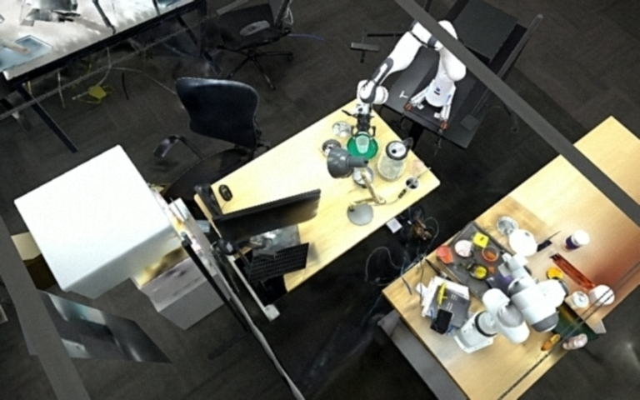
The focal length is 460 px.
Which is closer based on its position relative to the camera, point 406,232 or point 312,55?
point 406,232

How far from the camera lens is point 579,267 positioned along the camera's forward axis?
253.3cm

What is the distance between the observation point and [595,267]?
253.6 centimetres

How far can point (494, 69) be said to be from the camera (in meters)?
3.090

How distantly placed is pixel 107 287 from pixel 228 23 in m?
2.233

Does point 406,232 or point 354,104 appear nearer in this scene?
point 354,104

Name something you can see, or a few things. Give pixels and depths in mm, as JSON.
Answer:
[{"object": "clear electric kettle", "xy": [391, 166], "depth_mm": 2480}, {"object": "office chair", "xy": [262, 16], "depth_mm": 3523}, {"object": "grey box", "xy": [167, 283], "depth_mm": 2283}, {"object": "keyboard", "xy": [297, 254], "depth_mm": 2393}, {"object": "black computer monitor", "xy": [284, 222], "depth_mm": 2227}, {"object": "large white box", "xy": [126, 235], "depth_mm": 1844}]

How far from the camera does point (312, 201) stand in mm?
2090

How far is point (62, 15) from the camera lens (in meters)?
2.770

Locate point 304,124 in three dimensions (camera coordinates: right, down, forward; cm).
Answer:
(-12.6, -61.7, 372.9)

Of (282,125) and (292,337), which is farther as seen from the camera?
(282,125)

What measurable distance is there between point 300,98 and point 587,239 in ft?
7.784

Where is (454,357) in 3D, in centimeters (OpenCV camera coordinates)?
(68.2, 80.0, 230.8)

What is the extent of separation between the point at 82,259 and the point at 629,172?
304.1 centimetres

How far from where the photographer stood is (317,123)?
278.0cm

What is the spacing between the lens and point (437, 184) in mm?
2630

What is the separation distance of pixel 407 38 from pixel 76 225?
1.740m

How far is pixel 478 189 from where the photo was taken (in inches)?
138.89
